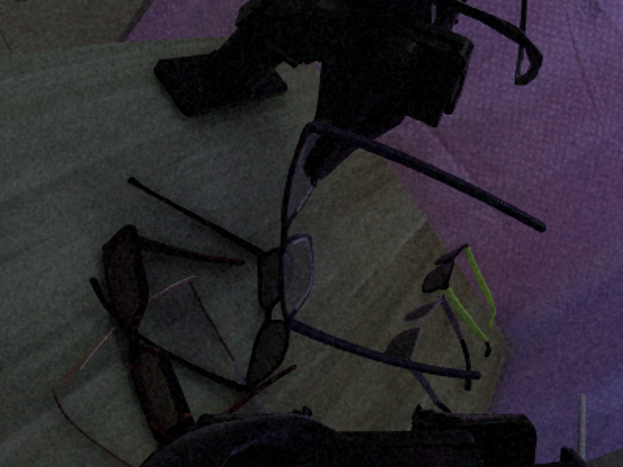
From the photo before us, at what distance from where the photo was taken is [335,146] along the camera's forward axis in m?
0.268

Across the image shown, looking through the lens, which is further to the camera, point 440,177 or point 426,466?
point 440,177

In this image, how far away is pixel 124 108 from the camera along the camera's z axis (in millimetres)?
438

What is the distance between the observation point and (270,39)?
48.0 cm

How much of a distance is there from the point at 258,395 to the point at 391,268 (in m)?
0.289

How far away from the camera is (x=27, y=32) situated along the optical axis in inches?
52.44

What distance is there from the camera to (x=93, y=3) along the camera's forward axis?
1.611m

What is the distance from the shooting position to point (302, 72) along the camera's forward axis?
728 mm

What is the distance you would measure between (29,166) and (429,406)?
0.454m

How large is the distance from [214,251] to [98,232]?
0.352 ft

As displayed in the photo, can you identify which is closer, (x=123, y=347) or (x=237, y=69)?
(x=123, y=347)

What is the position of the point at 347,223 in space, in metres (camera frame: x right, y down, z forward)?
(0.043, -0.012, 0.606)

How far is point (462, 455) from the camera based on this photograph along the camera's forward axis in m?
0.102

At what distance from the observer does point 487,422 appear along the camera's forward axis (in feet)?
0.380

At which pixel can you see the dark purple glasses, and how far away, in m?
[297, 253], 0.312 m

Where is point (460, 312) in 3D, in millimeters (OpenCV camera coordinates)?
(187, 101, 623)

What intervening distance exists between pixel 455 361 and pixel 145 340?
0.423m

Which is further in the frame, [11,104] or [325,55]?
[11,104]
